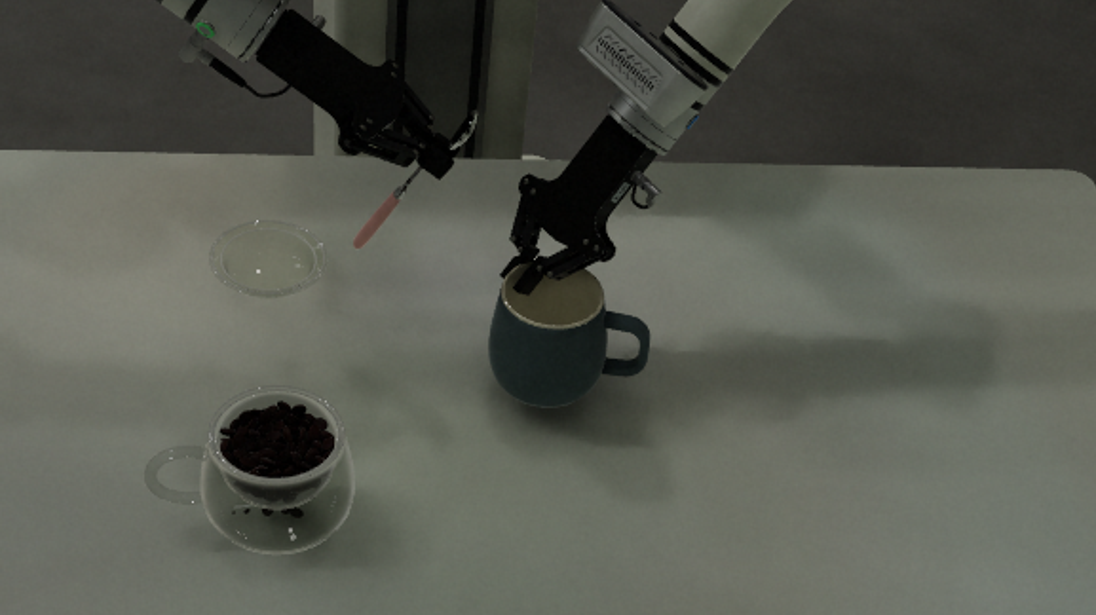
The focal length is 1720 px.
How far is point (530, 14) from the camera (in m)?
1.702
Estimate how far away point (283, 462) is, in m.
1.189
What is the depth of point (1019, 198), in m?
1.640
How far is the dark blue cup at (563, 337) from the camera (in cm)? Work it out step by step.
Real size ≈ 12.2 cm
Edge pixels: (490, 327), (649, 350)
Size in the image = √((649 − 490)² + (350 − 327)²) = 161 px
Depth = focal length × real size / size in the image = 1720 × 12.2 / 161 = 130.3 cm
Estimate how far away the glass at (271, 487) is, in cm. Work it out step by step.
Real size ≈ 11.3 cm
Edge pixels: (214, 413), (315, 544)
Size in the image = √((315 − 214)² + (544 − 413)²) = 165 px
Depth = focal length × real size / size in the image = 1720 × 11.3 / 165 = 117.8 cm
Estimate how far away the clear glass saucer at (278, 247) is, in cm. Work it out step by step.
Real size ≈ 9.3 cm
Edge pixels: (208, 260), (328, 260)
Size in the image = 328 − 208 = 120 px
Depth = focal length × real size / size in the image = 1720 × 9.3 / 120 = 133.3 cm
